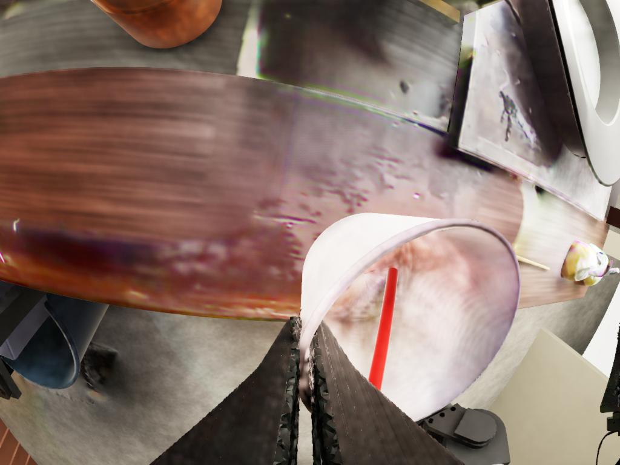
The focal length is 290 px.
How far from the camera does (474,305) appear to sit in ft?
0.368

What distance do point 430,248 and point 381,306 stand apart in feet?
0.151

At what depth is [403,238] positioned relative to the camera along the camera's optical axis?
70mm

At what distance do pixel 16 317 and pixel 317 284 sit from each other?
1.810 ft

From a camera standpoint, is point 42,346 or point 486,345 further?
point 42,346

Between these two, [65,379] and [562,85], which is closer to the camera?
[562,85]

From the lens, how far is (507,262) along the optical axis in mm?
86

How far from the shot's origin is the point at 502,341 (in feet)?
0.318

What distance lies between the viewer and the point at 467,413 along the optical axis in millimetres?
201

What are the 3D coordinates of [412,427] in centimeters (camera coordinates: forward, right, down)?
(3.8, 1.7, 3.3)

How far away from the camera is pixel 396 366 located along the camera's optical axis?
12.6cm

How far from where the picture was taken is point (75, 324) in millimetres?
582

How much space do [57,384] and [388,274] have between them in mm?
1048

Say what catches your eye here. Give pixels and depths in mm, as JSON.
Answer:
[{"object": "wrapped food", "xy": [580, 264], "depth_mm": 323}]

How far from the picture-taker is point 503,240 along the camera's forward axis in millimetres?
79

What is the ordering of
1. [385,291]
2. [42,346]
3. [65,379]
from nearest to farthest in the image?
[385,291], [65,379], [42,346]

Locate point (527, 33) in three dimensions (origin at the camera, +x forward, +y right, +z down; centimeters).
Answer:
(19.2, 23.6, -21.7)
